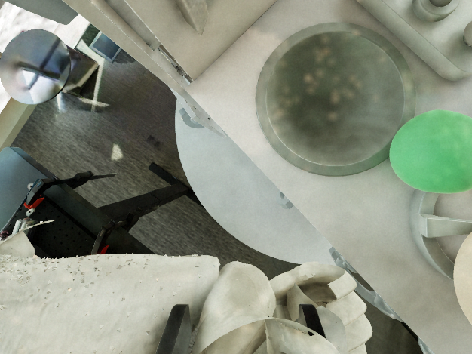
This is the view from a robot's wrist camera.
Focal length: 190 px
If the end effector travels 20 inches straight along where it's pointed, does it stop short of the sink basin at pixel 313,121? no
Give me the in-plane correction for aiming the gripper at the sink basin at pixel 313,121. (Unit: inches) right by 3.7 and up by 2.4
